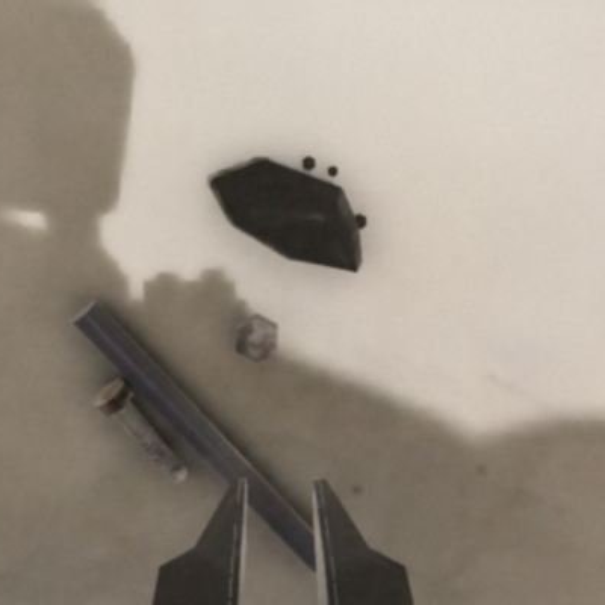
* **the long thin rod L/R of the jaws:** left
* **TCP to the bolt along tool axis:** 5 cm
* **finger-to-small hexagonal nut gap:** 6 cm
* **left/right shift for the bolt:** left: 4 cm
